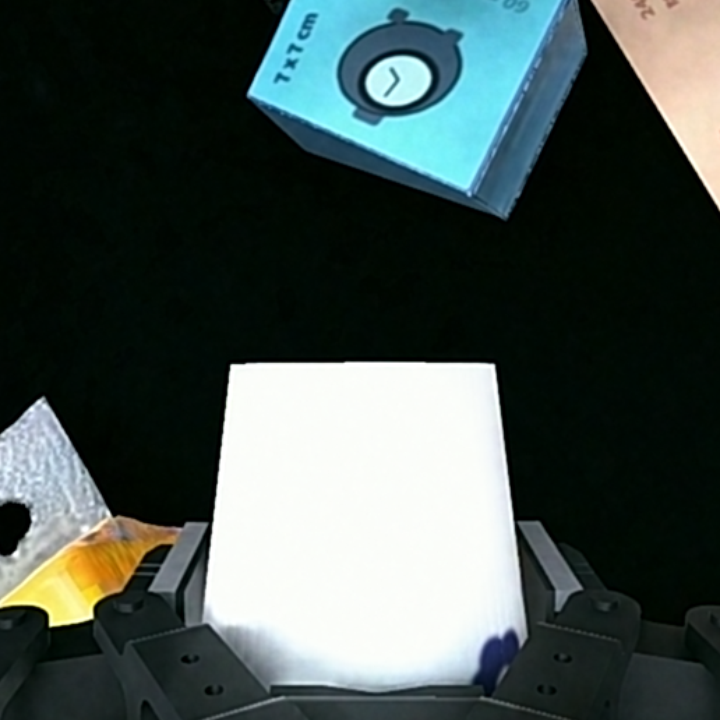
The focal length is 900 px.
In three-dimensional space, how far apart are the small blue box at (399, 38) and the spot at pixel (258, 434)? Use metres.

0.189 metres

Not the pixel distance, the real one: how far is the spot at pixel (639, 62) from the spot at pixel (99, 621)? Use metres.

0.283 metres

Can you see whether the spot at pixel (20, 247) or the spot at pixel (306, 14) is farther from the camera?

the spot at pixel (20, 247)

